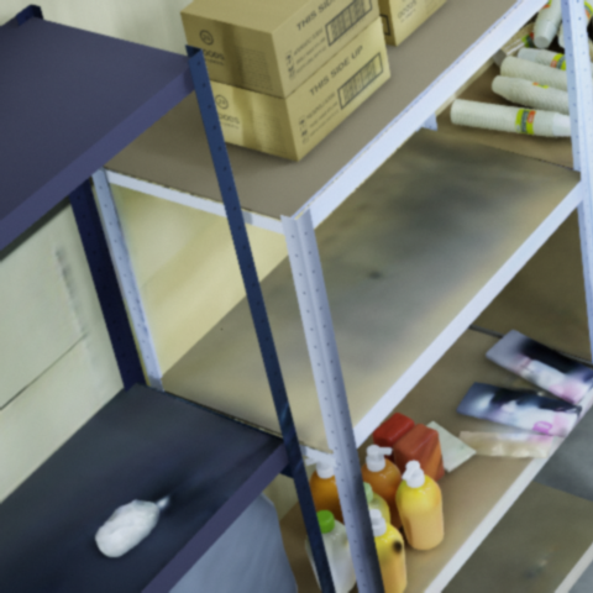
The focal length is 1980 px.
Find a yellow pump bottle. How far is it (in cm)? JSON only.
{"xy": [414, 497], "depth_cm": 380.2}
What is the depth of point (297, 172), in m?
3.173
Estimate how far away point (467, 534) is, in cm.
391.3
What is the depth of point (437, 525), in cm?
386.0
